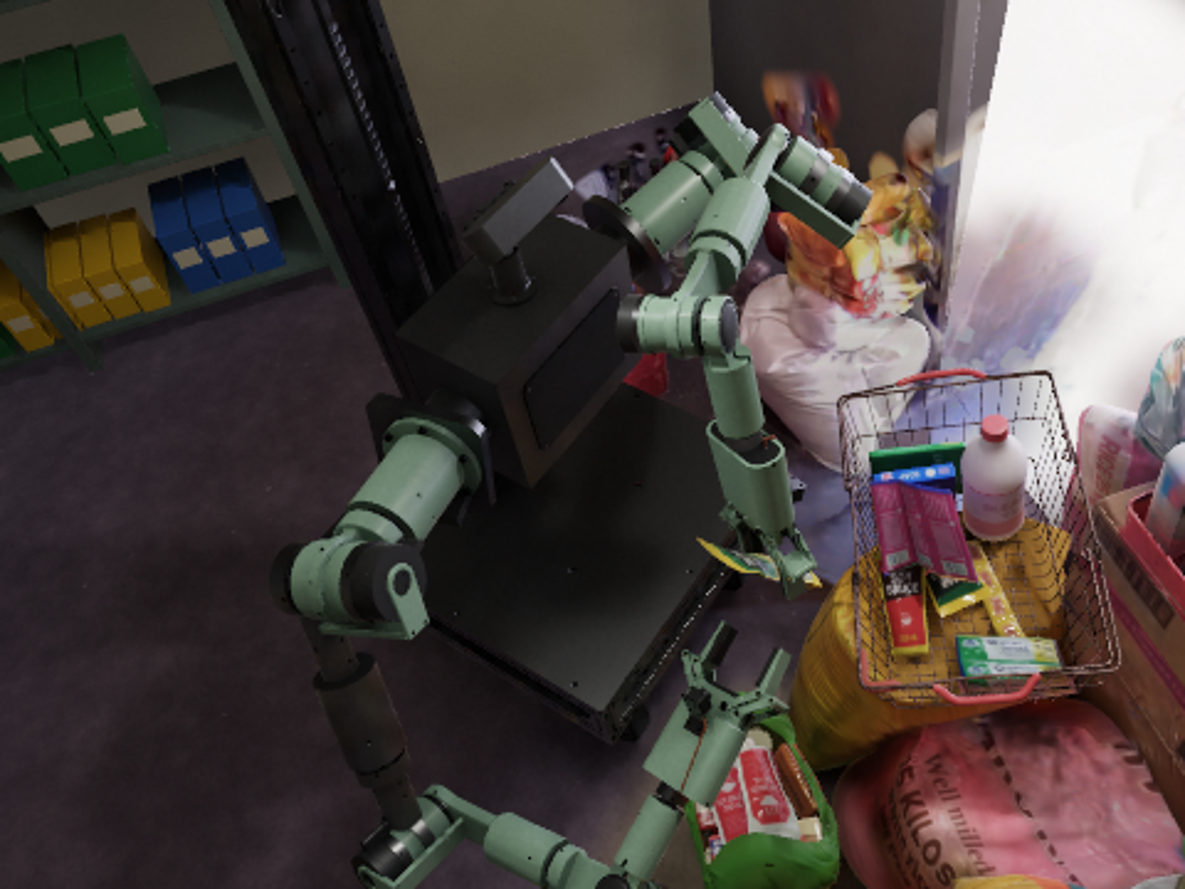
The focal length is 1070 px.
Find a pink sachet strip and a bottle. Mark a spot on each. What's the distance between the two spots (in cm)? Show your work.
Pink sachet strip: pixel (909, 529), depth ≈ 152.5 cm
Bottle: pixel (1001, 507), depth ≈ 152.2 cm
Gap across the image ≈ 13.3 cm
Depth gap = 152.5 - 152.2 = 0.3 cm
Distance = √(gap across the image² + depth gap²) = √(13.3² + 0.3²) = 13.3 cm
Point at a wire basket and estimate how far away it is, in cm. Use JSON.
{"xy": [855, 581], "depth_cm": 138.9}
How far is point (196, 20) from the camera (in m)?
2.30
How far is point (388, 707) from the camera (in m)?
1.27
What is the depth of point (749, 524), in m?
1.15
